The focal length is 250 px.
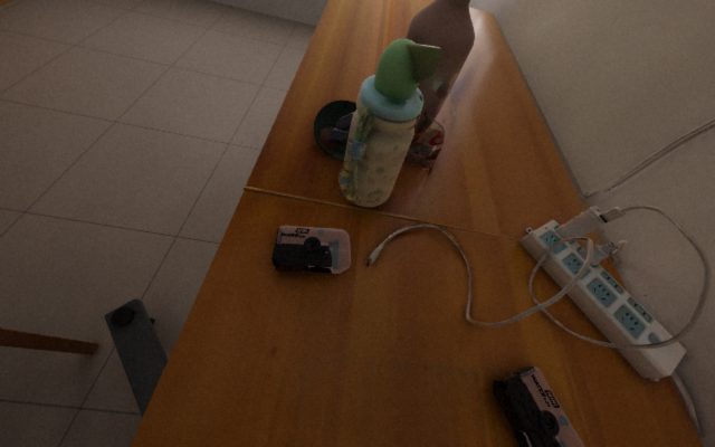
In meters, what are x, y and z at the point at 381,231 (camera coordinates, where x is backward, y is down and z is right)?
(-0.369, 0.012, 0.036)

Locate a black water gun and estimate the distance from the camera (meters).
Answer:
(318, 255), 0.305 meters

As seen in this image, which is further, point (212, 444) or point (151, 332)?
point (151, 332)

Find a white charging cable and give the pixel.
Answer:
[618, 210]

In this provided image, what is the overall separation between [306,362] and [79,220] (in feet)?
4.474

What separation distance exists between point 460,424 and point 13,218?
66.41 inches

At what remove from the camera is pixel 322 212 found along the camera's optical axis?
369 mm

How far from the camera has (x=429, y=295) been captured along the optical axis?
1.080 feet

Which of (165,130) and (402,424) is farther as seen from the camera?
(165,130)

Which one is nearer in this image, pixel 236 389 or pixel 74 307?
pixel 236 389

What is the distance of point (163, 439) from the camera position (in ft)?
0.720

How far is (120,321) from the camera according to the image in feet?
2.500

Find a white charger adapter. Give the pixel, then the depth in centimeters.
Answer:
[589,216], 34.1 centimeters

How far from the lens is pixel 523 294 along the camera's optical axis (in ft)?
1.159

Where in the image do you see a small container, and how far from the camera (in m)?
[435, 142], 0.421 m

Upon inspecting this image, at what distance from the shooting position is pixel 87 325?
0.863 metres

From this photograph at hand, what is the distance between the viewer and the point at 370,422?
249mm

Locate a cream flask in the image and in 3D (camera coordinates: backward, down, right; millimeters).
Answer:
(360, 179), at (-329, -58, 4)

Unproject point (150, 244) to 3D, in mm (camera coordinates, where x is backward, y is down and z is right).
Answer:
(-1041, 86, -866)

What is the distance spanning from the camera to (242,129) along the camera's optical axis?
1475 mm

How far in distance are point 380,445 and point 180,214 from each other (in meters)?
1.243

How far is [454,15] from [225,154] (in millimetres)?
1359
